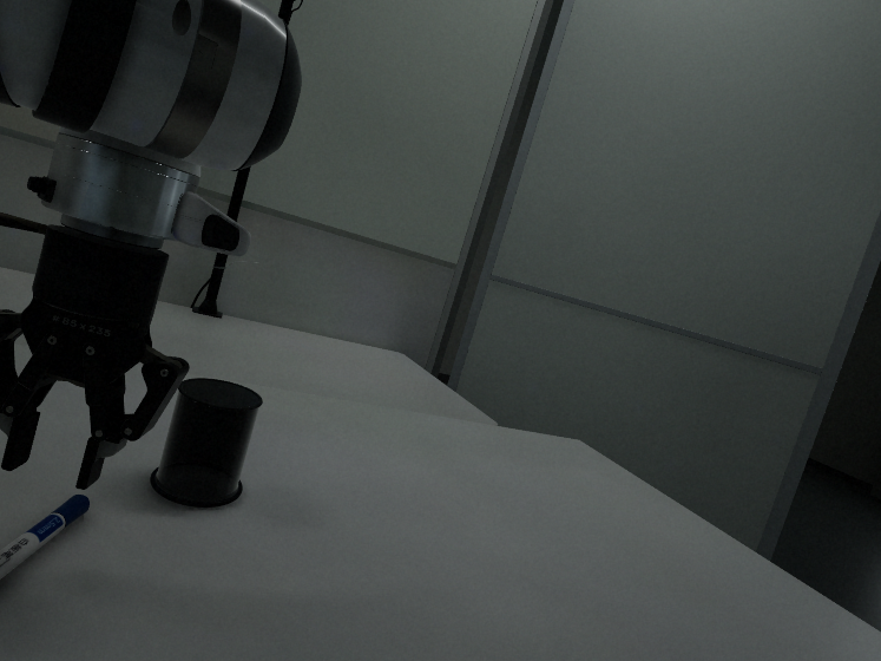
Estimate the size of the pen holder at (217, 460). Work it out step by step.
Real span ≈ 12.7 cm
Edges: (191, 506), (220, 380)
Span in the image = √((220 − 191)² + (506 − 380)²) = 129 px
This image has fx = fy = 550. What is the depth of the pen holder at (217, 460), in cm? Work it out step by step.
Depth = focal length × real span / span in the image = 550 × 12.7 / 129 = 54.1 cm
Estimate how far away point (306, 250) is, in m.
1.58
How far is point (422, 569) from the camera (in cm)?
52.9
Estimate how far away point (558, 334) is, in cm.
165.5
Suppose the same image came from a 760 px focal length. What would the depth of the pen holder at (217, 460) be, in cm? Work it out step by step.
Depth = focal length × real span / span in the image = 760 × 12.7 / 129 = 74.8 cm
